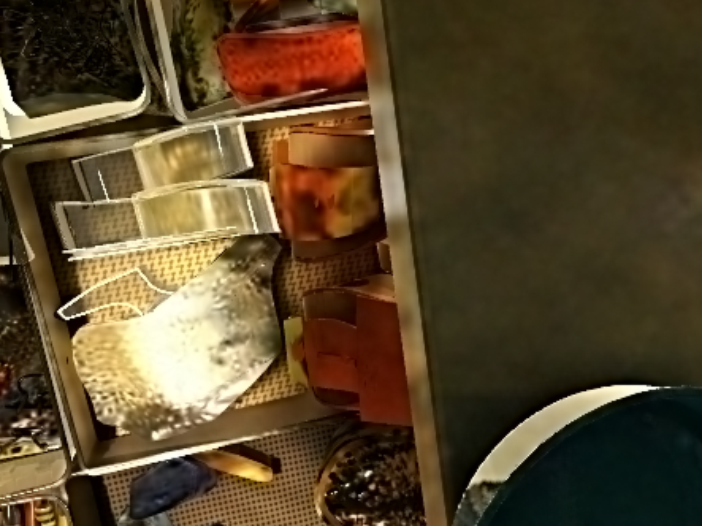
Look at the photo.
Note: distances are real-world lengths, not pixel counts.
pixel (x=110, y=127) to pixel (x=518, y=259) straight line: 25 cm.
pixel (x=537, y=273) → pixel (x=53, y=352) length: 23 cm.
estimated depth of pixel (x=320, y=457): 42 cm.
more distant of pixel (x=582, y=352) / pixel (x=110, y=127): Pixel (x=110, y=127).
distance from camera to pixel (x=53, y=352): 35 cm.
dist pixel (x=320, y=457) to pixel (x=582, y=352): 23 cm.
